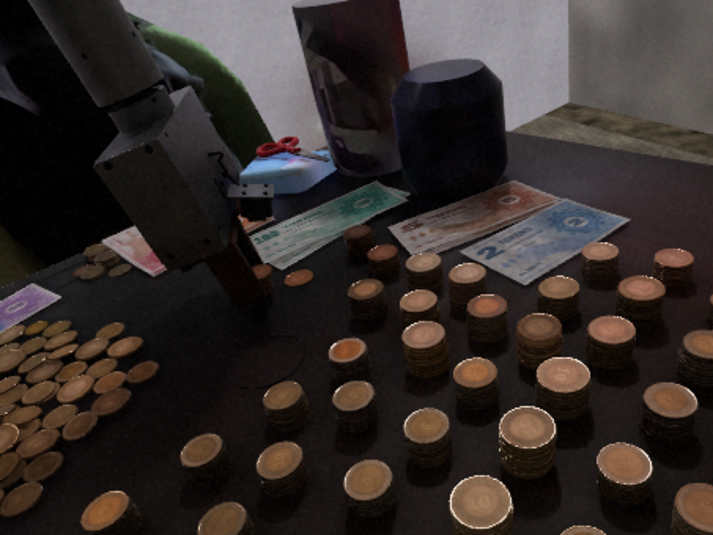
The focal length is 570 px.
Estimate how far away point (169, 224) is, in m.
0.372
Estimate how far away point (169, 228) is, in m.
0.374
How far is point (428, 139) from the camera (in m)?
0.543
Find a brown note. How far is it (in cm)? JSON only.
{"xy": [480, 217], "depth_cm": 53.9}
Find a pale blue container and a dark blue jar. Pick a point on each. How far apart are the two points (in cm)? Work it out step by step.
Pale blue container: pixel (282, 166), depth ≈ 69.8 cm
Dark blue jar: pixel (469, 99), depth ≈ 52.3 cm
Offset in the image plane ≈ 21.0 cm
Depth offset = 69.8 − 52.3 = 17.5 cm
Straight-line distance = √(offset in the image plane² + depth offset²) = √(21.0² + 17.5²) = 27.3 cm
